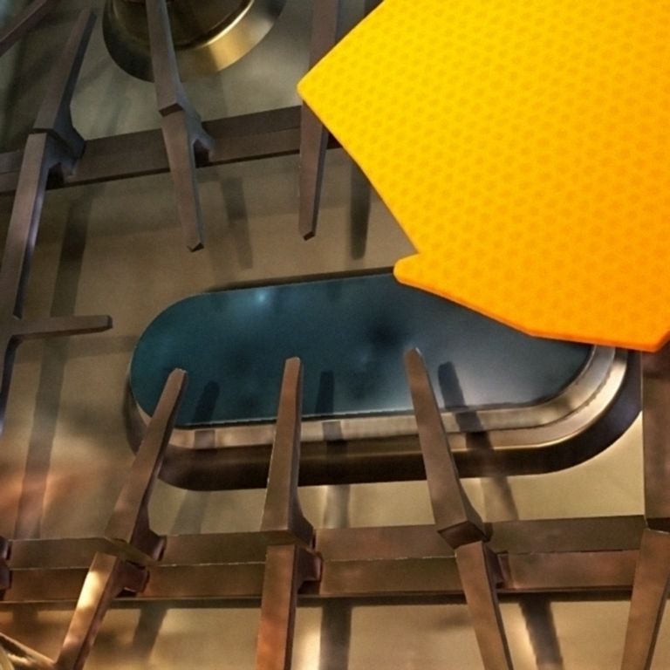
Question: The spot at pixel 410,541: less than 35 cm from camera?
Answer: no

Question: depth from camera for the spot at pixel 646,56
Answer in a sentence.
Answer: The camera's distance to the spot at pixel 646,56 comes out to 44.7 cm.

Question: Distance of the spot at pixel 130,35 from the lens? Answer in a sentence.
Answer: The image puts the spot at pixel 130,35 at a depth of 78.5 cm.

Question: Estimate how far from the lens the spot at pixel 634,140 is. Answer in a sentence.
Answer: Looking through the camera, the spot at pixel 634,140 is about 43.7 cm away.

Question: What's the depth of the spot at pixel 630,336 in this frame? Answer in a sentence.
Answer: The estimated depth of the spot at pixel 630,336 from the camera is 41.6 cm.

Question: How much further away from here is the spot at pixel 328,268 than the spot at pixel 344,572? Answer in a sentence.
Answer: Along the optical axis, the spot at pixel 328,268 is offset behind the spot at pixel 344,572 by 11.8 cm.

